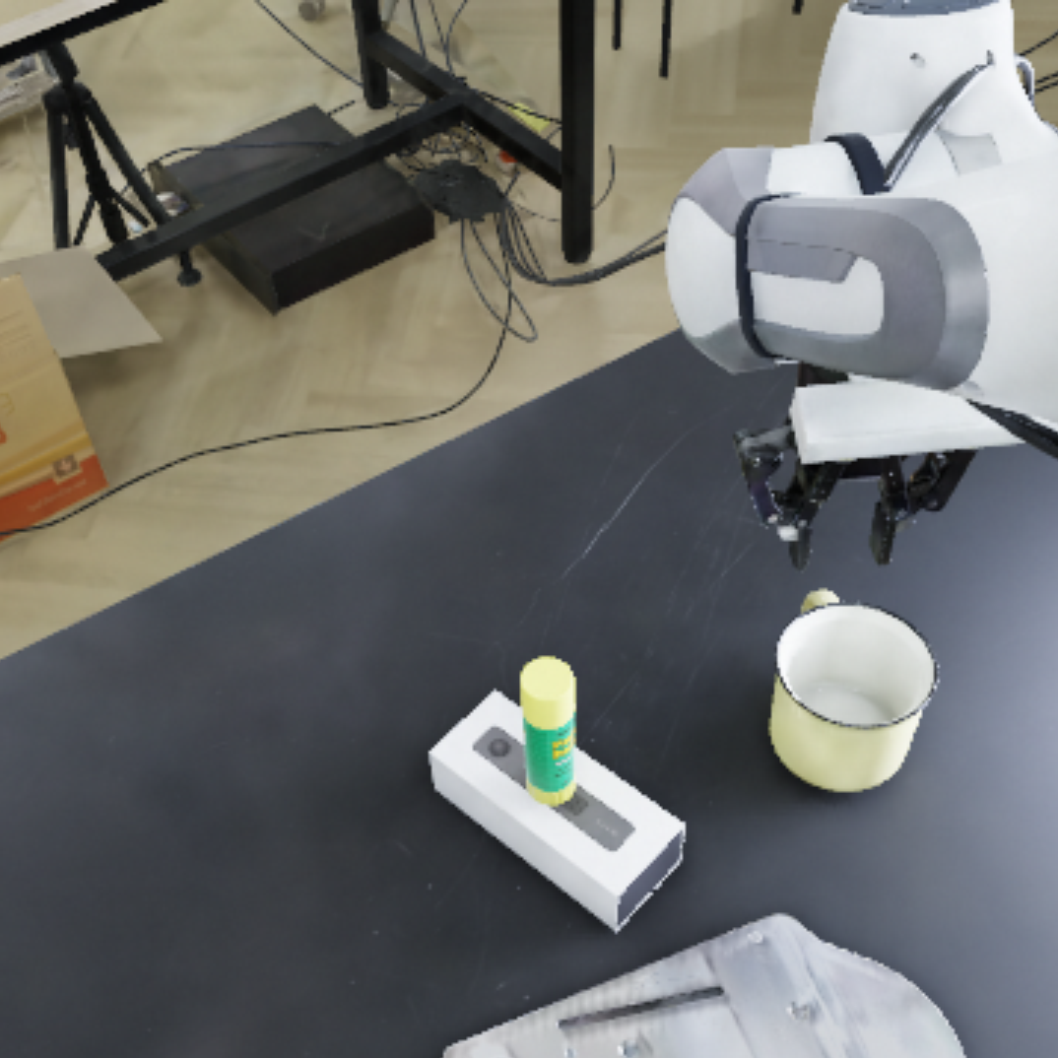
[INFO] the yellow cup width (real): 9 centimetres
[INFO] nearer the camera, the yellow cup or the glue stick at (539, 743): the glue stick
